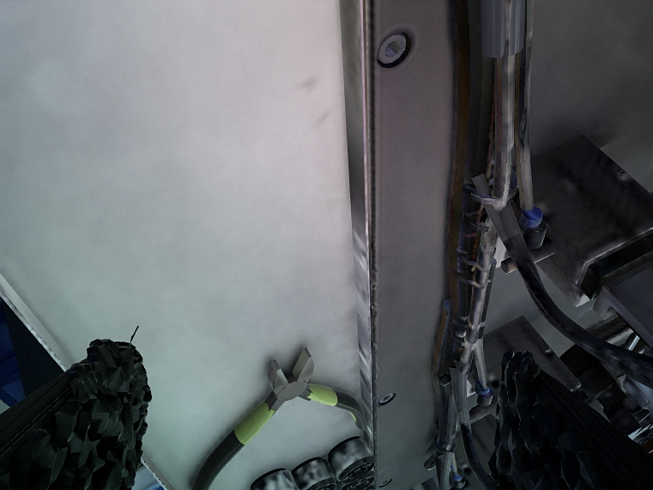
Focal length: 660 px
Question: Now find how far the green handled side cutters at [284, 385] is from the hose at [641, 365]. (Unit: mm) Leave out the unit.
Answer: 210

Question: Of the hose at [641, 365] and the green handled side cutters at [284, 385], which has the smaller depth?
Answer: hose

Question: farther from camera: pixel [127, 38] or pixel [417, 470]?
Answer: pixel [417, 470]

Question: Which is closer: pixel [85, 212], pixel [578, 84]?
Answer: pixel [85, 212]

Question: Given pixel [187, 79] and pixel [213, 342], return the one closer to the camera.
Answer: pixel [187, 79]

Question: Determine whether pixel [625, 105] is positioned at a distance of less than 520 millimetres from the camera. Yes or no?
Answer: Yes

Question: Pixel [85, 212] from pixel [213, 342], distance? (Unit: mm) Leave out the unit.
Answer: 124

